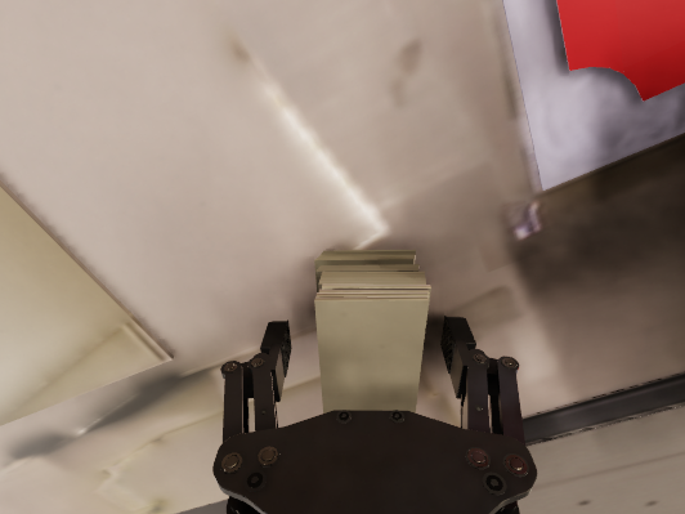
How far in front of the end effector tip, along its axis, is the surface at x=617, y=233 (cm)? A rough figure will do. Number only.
1

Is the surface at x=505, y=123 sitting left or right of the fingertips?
right

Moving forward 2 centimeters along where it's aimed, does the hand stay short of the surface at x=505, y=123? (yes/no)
No.

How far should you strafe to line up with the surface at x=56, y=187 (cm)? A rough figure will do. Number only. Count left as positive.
+12

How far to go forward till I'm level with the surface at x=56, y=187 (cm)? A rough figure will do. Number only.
1

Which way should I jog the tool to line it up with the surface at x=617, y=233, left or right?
right

